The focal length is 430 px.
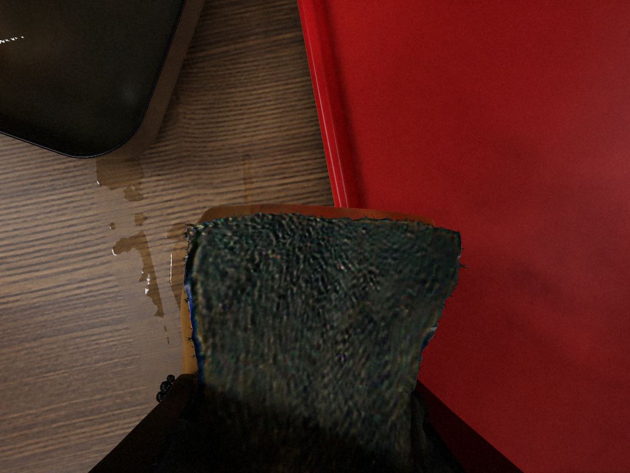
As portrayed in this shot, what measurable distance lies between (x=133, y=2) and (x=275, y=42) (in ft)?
0.221

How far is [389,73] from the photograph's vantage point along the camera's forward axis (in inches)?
8.32

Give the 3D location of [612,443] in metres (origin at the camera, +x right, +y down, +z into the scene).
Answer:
(0.146, 0.102, 0.220)

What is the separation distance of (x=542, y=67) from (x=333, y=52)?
104 millimetres

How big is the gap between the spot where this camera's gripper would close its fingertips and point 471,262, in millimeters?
146

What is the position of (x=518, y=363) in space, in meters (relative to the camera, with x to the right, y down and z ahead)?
(0.099, 0.062, 0.216)

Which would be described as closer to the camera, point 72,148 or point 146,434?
point 146,434

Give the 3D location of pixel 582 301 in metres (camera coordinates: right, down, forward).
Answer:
(0.131, 0.032, 0.220)

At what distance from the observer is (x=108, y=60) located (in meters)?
0.193

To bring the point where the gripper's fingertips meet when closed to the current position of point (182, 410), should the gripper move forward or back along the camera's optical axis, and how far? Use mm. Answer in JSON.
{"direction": "back", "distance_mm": 21}

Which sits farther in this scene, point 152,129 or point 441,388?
point 441,388

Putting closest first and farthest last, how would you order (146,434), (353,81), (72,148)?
1. (146,434)
2. (72,148)
3. (353,81)

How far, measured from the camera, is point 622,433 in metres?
0.221

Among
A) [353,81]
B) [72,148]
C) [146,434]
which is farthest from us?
[353,81]

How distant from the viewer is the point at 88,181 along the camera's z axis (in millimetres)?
199

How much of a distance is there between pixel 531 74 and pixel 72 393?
0.887ft

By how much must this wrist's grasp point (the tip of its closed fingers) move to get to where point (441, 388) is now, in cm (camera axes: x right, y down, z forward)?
(6.3, 3.9, 11.9)

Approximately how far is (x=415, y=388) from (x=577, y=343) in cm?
17.4

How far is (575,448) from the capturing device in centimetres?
21.8

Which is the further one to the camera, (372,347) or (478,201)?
(478,201)

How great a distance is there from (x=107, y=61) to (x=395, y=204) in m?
0.150

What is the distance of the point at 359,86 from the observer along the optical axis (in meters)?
0.210

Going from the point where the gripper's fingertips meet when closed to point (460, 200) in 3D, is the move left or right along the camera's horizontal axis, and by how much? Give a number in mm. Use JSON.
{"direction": "right", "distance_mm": 73}

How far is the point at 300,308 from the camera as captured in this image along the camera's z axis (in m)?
0.079

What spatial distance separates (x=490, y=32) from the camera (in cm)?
21.7

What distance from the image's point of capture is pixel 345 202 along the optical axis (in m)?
0.192

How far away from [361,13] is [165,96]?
10.2cm
